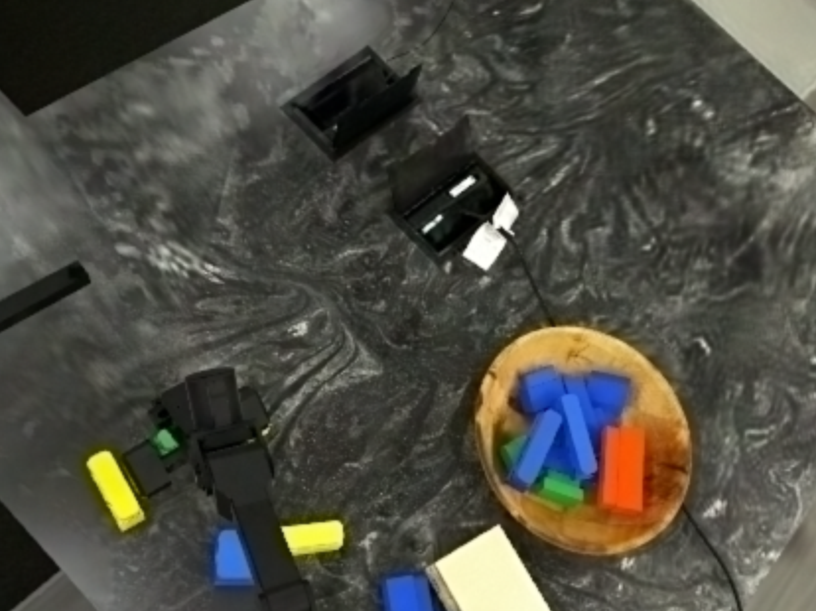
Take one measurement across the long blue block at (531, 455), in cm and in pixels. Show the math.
Physical span ≈ 13.1 cm
Edges: (516, 488), (553, 410)
Span in the image = √((553 - 516)² + (488 - 410)²) = 86 px
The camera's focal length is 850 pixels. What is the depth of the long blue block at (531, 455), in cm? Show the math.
Distance from the camera = focal length × physical span / span in the image = 850 × 13.1 / 86 = 129.5 cm
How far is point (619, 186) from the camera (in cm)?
158.9
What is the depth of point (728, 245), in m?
1.605
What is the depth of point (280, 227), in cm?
135.8
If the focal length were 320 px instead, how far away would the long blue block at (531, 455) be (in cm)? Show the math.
Distance from the camera = focal length × physical span / span in the image = 320 × 13.1 / 86 = 48.7 cm
